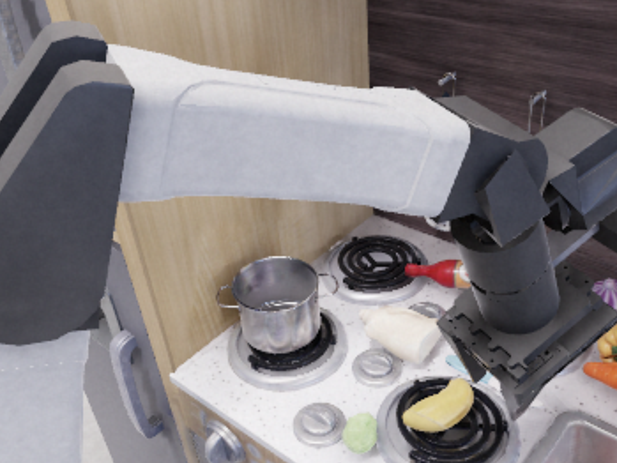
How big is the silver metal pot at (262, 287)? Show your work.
Real size ≈ 10.8 cm
Edge pixels: (251, 346), (293, 258)
Size in pixels = √((293 - 251)² + (346 - 258)²) = 98 px
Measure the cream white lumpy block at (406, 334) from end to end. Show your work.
Real size ≈ 8.8 cm
Edge pixels: (359, 317), (434, 344)
Size in pixels = √((434 - 359)² + (344 - 317)²) = 80 px
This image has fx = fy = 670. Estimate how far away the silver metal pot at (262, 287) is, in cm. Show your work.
Distance from the camera = focal length · real size / size in pixels = 670 · 10.8 / 98 = 73.8 cm
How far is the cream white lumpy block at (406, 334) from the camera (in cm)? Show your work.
Distance from the camera = focal length · real size / size in pixels = 670 · 8.8 / 80 = 73.7 cm
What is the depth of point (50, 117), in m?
0.246
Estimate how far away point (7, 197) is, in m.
0.255
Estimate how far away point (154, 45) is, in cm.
58.0
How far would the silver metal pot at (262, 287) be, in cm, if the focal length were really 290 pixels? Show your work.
Distance from the camera = focal length · real size / size in pixels = 290 · 10.8 / 98 = 32.0 cm
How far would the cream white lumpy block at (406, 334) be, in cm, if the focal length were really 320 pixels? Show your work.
Distance from the camera = focal length · real size / size in pixels = 320 · 8.8 / 80 = 35.2 cm
